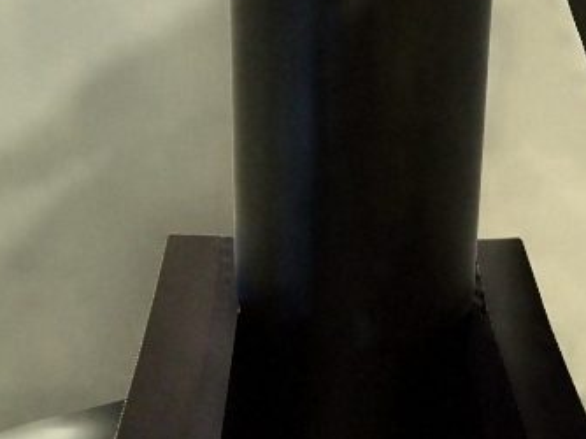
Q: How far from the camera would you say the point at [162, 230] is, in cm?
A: 14.6
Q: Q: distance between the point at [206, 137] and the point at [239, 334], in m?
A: 0.045
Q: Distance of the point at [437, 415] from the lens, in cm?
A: 10.4
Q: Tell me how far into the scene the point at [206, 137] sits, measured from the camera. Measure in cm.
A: 14.4
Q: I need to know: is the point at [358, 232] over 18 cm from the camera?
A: No
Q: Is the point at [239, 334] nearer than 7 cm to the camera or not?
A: No
